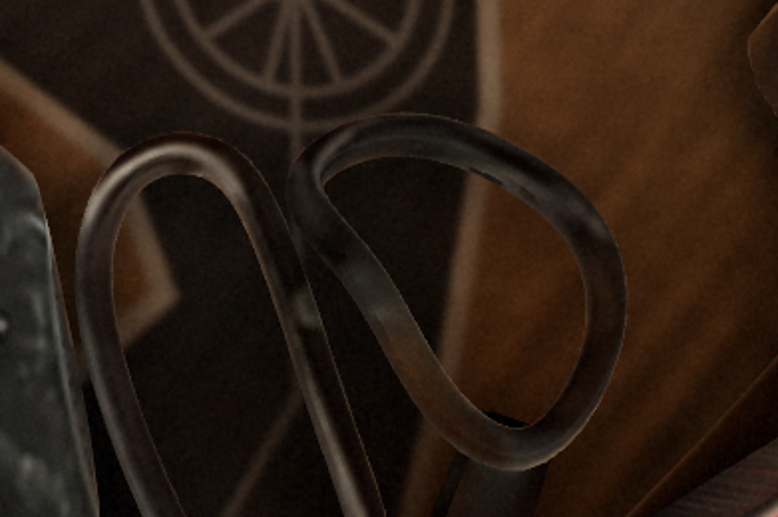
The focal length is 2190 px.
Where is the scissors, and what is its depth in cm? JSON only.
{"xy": [512, 466], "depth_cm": 31.0}
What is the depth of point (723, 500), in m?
0.311
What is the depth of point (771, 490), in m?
0.307
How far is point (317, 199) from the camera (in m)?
0.321
